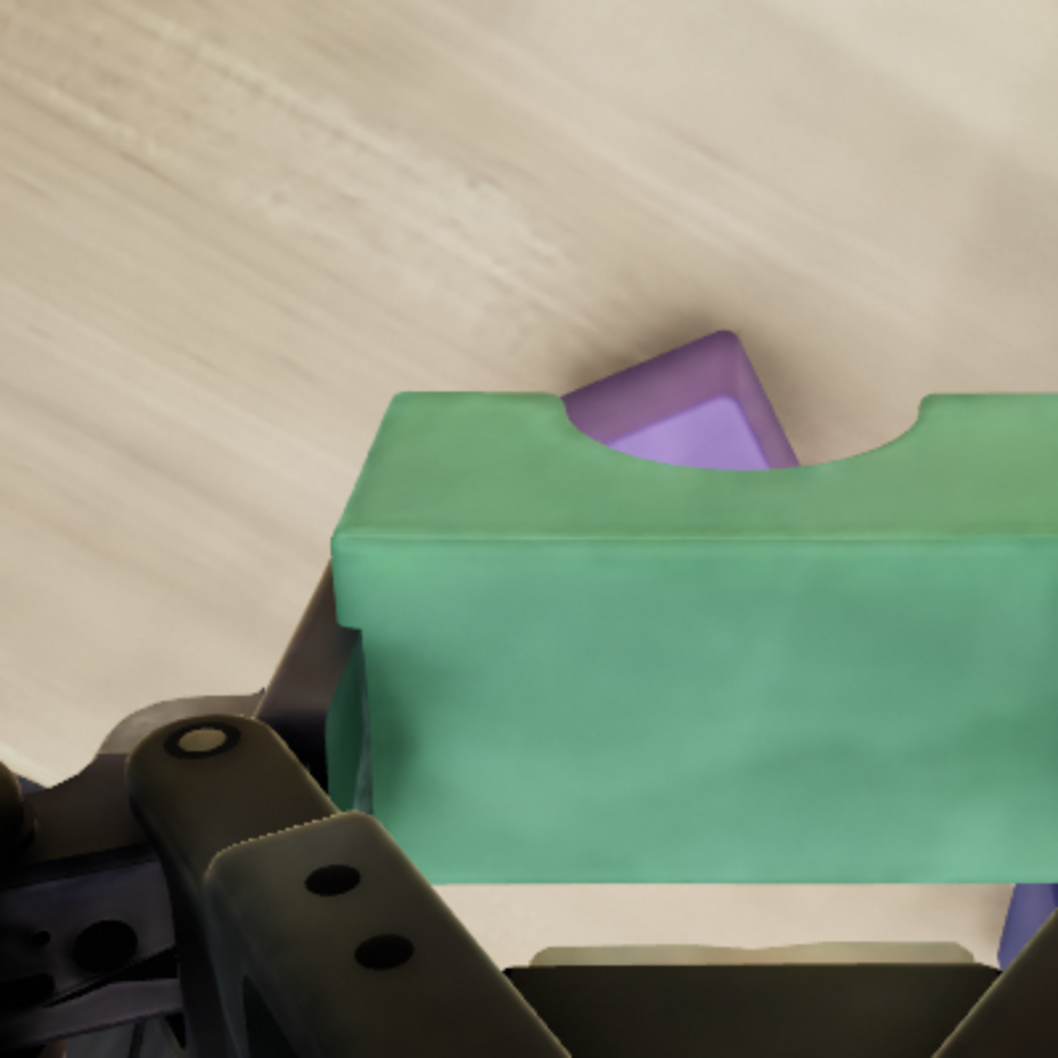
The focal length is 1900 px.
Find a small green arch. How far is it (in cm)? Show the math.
Location: (977, 665)
Edges: (749, 470), (749, 882)
Span in the image = 882 - 470 = 412 px
True span: about 3.9 cm
Depth = focal length * true span / span in the image = 1900 * 3.9 / 412 = 18.0 cm
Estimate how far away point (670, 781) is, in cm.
17.7
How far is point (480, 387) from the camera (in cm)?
35.5
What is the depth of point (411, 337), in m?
0.351
